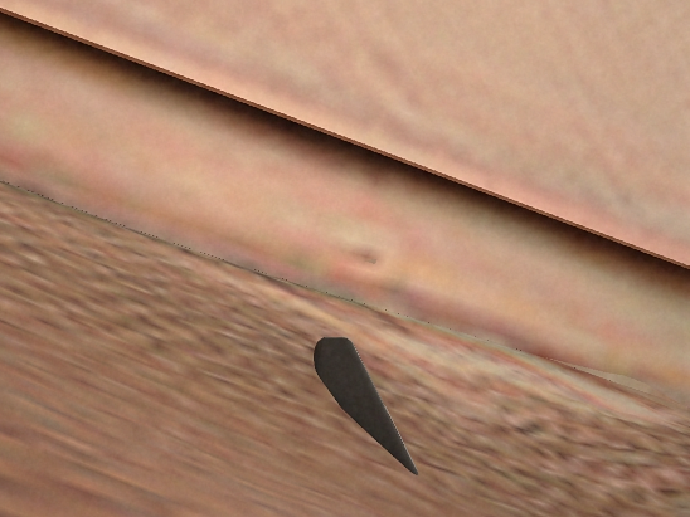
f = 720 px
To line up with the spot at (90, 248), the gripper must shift left.
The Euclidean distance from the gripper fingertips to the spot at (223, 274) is 2.3 cm.
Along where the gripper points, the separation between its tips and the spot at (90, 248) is 0.8 cm.
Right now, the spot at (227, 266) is 2.6 cm from the gripper tips.
